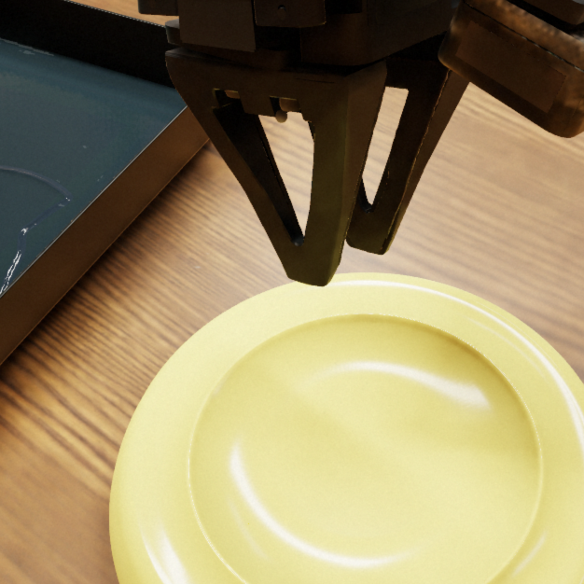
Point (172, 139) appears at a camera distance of 50.1cm.
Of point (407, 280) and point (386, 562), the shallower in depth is point (386, 562).
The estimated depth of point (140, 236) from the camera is 50.5cm.
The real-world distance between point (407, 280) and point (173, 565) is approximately 14.3cm.
